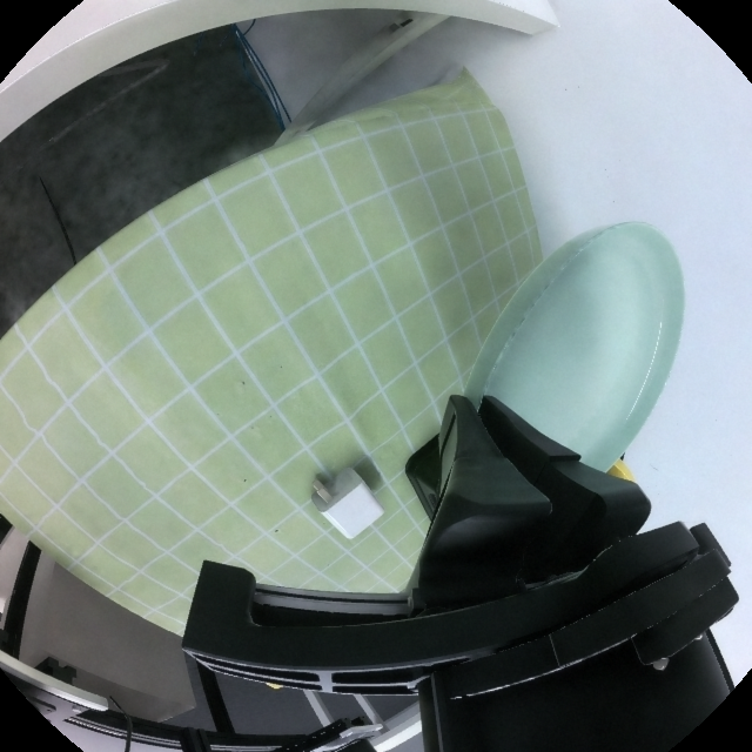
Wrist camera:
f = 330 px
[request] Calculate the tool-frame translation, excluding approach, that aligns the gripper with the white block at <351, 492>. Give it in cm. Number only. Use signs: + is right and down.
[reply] (-5.3, 13.0)
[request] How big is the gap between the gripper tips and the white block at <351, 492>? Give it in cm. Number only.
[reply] 16.1
